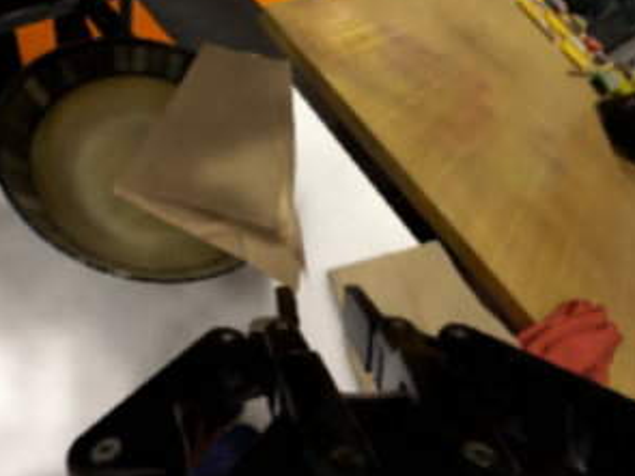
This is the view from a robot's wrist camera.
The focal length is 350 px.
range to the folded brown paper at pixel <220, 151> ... 22.8 cm
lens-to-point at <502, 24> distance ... 106.7 cm
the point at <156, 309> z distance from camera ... 28.9 cm
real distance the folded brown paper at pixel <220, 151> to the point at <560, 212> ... 76.0 cm
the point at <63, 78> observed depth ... 22.0 cm
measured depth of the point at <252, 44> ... 156.9 cm
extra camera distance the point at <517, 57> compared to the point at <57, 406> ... 79.1 cm
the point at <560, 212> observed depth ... 77.5 cm
